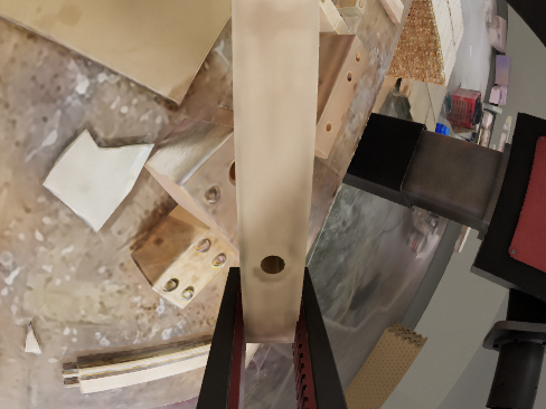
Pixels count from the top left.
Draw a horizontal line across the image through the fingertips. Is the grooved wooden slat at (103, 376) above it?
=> no
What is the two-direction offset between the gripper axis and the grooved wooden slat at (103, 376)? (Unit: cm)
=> 18.4cm left, 20.4cm down
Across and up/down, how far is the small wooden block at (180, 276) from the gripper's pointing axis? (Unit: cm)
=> 7.4cm left, 7.5cm down
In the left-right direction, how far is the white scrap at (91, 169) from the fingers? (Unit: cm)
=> 13.7cm left
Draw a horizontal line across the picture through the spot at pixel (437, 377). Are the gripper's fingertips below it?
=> no
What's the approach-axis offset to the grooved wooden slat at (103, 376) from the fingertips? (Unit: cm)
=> 4.3cm
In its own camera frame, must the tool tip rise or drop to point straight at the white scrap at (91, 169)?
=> up
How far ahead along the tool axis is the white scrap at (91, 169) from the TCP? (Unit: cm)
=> 9.5cm
